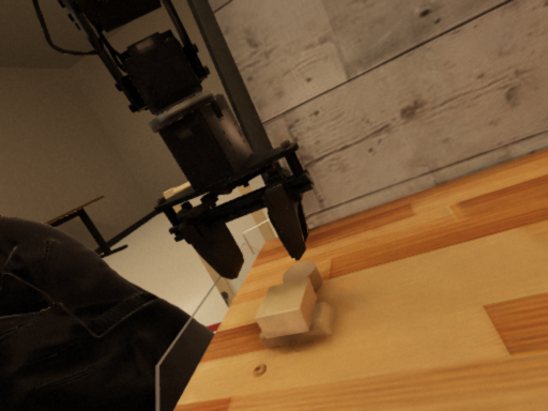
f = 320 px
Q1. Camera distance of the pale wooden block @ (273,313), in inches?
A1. Approx. 7.0 inches

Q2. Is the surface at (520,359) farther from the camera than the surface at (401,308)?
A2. No

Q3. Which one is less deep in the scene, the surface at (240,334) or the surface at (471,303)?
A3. The surface at (471,303)

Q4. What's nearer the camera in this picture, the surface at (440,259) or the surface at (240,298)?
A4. The surface at (440,259)

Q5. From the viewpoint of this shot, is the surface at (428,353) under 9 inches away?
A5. Yes

